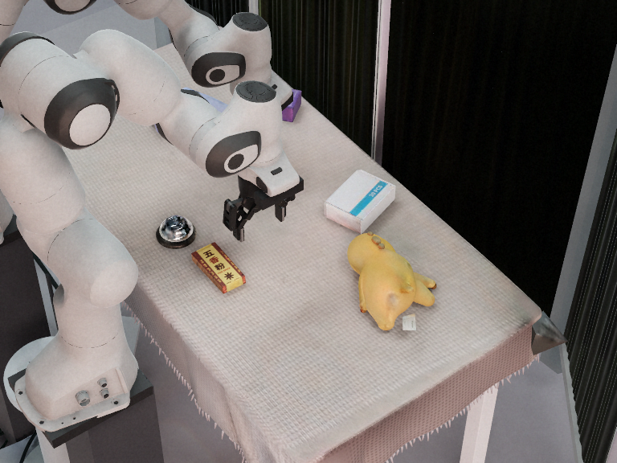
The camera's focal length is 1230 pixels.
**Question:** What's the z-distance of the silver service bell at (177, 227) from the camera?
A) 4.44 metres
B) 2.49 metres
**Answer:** B

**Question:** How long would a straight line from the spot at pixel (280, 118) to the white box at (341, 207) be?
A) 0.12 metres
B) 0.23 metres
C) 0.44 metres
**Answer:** C

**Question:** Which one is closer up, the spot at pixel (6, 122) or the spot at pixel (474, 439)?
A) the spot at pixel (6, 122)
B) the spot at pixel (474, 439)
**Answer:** A

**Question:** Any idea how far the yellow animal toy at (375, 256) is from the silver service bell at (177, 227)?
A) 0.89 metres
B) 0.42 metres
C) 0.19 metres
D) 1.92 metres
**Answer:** B

